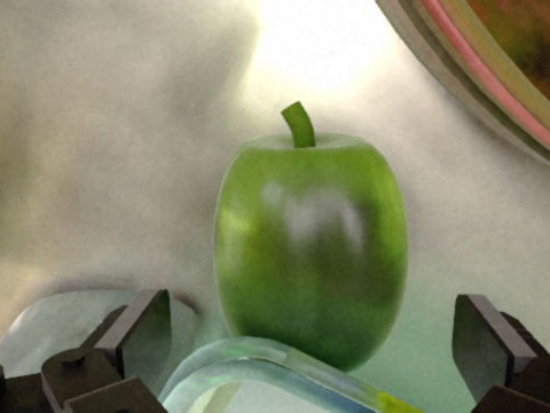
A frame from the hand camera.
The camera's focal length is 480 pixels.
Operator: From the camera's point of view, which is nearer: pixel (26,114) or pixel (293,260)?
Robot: pixel (293,260)
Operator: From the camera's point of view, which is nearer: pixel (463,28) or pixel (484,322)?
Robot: pixel (484,322)
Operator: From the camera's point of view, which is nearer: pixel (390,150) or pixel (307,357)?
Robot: pixel (307,357)
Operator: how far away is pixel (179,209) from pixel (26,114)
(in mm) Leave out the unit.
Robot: 85
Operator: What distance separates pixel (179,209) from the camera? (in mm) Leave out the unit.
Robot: 247
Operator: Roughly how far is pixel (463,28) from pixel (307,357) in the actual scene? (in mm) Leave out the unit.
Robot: 122
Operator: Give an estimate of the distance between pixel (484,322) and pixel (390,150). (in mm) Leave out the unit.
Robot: 130
